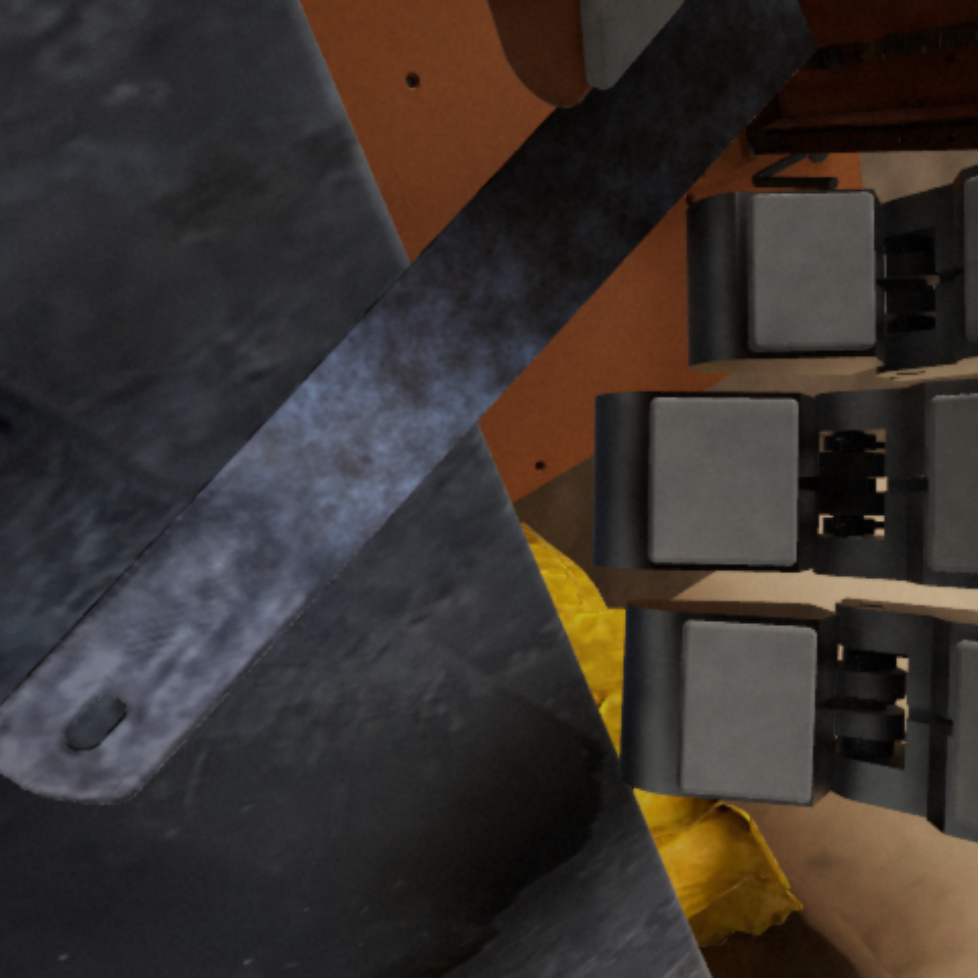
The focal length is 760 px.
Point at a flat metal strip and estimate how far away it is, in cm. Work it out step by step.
Position in the image: (708, 56)
Edges: (344, 336), (457, 442)
Span in the image = sqrt((457 - 344)**2 + (442 - 336)**2) = 155 px
Physical span ~ 2.7 cm
Depth = focal length * physical span / span in the image = 760 * 2.7 / 155 = 13.2 cm
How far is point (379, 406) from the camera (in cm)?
12.6
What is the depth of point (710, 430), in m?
0.119
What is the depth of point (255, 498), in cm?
12.2
